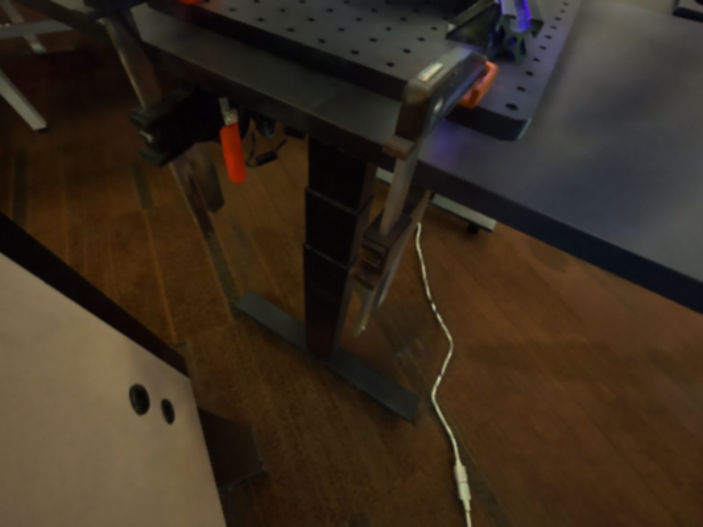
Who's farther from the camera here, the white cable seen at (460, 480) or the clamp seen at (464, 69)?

white cable

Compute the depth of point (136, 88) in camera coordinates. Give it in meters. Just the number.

0.210

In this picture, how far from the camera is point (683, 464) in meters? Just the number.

0.876

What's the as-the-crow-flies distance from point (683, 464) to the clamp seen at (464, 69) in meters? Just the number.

1.300

